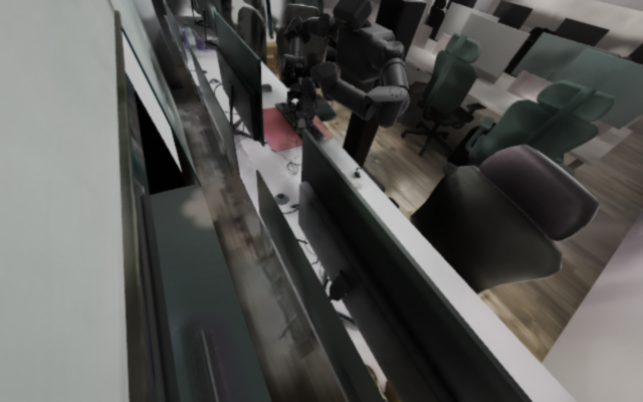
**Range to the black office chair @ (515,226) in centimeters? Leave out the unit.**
78.3

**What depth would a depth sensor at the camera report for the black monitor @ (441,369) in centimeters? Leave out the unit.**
33.9

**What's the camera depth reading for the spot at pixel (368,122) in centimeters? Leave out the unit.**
133.7

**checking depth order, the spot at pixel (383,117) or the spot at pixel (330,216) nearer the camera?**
spot at pixel (330,216)

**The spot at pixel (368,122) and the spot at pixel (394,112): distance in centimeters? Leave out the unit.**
66.3

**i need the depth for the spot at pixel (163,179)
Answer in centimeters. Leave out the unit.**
202.3

